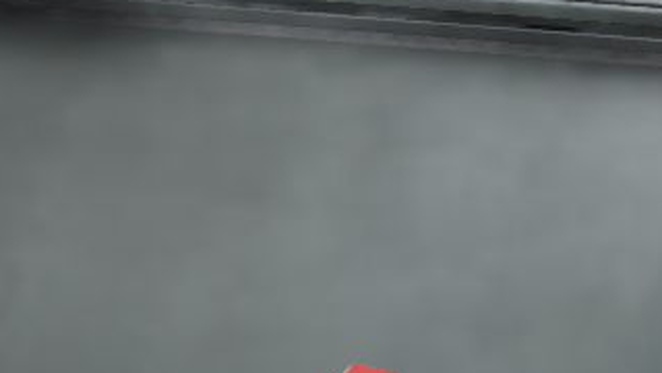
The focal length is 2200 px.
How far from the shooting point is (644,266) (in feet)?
2.587

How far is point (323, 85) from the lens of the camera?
3.077 ft

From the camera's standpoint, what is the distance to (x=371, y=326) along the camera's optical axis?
73.3 centimetres

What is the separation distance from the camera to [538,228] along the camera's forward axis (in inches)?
32.04

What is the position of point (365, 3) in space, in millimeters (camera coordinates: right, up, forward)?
(16, 83, 1000)

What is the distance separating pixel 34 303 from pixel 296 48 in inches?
10.83

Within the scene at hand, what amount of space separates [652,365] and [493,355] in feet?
0.173

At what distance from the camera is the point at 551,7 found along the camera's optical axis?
39.19 inches

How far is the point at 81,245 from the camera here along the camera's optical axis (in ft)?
2.557

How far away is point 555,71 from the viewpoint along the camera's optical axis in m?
0.971

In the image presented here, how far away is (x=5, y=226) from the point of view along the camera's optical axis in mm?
790

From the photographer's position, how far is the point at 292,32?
3.287ft

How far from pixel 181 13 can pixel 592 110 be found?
20.1cm

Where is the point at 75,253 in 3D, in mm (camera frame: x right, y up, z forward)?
(-89, -23, 773)

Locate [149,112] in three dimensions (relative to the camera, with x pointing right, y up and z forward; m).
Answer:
(-0.073, 0.030, 0.898)
